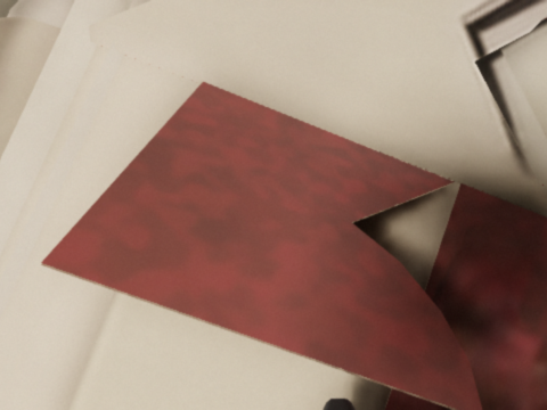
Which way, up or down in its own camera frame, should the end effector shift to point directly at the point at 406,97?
up
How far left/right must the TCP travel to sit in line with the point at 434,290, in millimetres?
right: 24 mm
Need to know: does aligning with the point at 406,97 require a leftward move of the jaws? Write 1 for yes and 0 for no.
0
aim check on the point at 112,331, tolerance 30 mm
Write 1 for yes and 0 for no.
0
